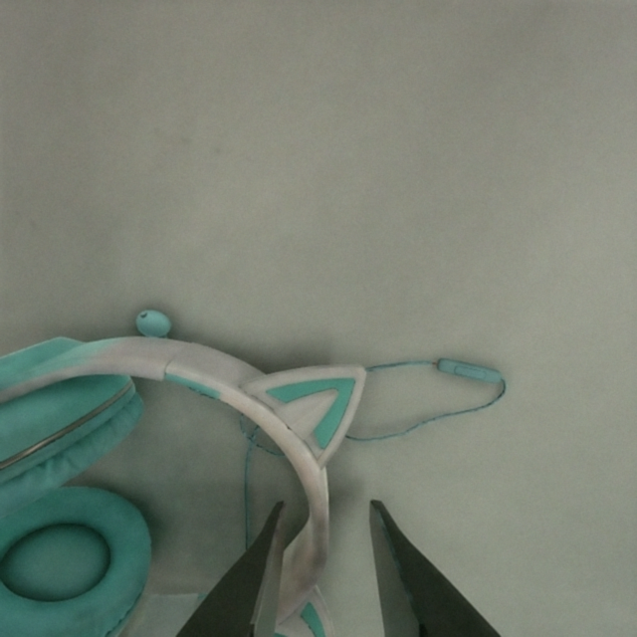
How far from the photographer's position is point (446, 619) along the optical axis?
8.9 cm

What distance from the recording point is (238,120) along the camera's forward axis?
0.13 m

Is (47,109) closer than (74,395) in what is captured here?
No

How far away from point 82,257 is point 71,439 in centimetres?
9.4

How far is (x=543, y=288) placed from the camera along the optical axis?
0.13 meters

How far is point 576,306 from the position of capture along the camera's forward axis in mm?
132

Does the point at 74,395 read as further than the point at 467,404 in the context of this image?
No

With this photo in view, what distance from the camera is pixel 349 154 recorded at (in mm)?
131

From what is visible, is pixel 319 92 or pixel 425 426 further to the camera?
pixel 425 426

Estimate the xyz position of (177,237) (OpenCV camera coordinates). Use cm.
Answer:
(-6.9, -4.0, 15.0)

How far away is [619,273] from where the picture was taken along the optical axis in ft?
0.41

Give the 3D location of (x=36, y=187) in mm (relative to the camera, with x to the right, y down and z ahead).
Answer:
(-143, -66, 154)

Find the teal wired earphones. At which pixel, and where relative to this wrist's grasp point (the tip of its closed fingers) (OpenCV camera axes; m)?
(453, 369), offset (0.058, -0.081, -0.011)

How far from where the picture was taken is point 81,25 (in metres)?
0.13

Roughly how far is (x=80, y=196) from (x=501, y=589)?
1.009 ft

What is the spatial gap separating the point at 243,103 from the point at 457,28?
3.48 inches

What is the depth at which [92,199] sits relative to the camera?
0.498ft

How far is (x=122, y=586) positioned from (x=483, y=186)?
0.835 feet
